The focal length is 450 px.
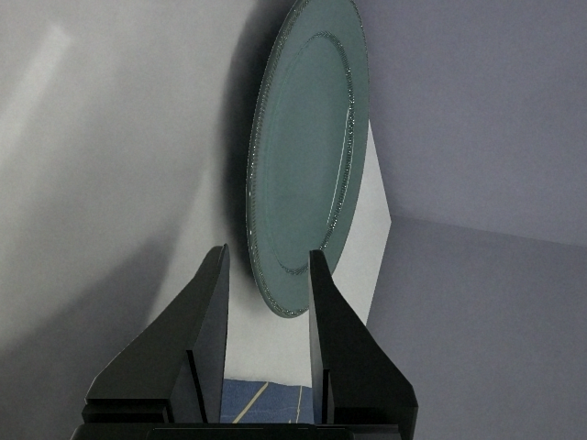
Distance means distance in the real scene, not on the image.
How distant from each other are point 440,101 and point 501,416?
17.96 inches

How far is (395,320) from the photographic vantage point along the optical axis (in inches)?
28.88

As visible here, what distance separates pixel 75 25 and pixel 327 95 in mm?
227

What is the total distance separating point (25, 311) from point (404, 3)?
0.360 meters

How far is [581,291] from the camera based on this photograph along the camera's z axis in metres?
0.668

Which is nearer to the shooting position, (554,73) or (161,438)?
(161,438)

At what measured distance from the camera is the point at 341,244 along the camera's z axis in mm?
396

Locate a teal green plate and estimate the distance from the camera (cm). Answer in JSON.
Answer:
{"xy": [325, 165], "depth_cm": 36.7}

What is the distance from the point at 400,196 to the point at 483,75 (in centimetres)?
31.1

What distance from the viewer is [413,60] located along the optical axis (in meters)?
0.432

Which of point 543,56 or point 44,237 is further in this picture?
point 543,56

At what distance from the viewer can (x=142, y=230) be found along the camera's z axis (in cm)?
18.3

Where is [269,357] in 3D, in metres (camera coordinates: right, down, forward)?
(-0.018, 0.103, 0.340)

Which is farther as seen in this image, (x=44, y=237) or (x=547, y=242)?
(x=547, y=242)

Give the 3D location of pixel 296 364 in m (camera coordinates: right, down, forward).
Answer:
(0.003, 0.129, 0.406)

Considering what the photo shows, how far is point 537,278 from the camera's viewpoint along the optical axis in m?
0.693

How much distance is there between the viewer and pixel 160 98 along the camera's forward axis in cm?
18.0

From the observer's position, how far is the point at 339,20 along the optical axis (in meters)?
0.301
